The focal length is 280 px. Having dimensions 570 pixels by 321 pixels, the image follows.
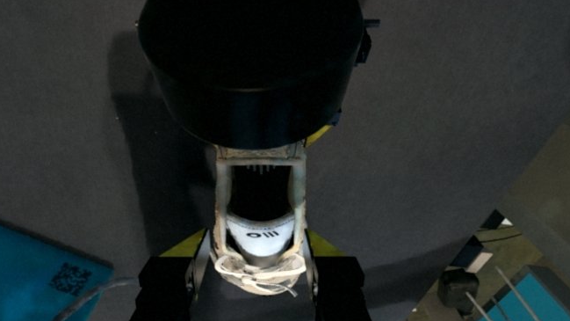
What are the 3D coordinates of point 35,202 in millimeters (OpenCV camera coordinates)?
(-322, 54, 336)

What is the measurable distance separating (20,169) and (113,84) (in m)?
0.173

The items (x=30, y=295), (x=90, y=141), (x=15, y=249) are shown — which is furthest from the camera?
(x=15, y=249)

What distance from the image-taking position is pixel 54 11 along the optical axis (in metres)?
0.231

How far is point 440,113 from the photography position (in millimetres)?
303

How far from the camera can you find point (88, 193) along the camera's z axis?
33.3 centimetres

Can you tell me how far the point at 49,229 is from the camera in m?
0.360

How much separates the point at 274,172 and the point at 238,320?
1.169ft

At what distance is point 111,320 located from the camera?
48.2 cm

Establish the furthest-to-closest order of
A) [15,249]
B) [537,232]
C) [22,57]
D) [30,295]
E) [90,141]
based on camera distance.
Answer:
[537,232] > [15,249] > [30,295] > [90,141] > [22,57]

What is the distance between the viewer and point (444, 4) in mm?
249

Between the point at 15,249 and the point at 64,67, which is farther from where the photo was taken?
the point at 15,249

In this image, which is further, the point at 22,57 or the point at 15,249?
the point at 15,249

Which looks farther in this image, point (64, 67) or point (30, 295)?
point (30, 295)

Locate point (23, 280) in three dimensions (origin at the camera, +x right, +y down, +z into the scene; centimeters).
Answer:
(-33.2, 15.2, 32.7)

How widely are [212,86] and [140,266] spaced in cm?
43.3

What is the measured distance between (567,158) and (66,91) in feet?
2.298

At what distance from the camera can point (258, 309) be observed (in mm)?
479

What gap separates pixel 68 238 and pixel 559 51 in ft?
1.992

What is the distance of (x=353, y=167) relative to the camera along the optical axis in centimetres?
33.2

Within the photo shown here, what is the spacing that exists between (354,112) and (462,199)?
196mm

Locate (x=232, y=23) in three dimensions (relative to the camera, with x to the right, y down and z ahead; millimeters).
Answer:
(-17, -43, 87)

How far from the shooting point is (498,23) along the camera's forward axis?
10.24 inches
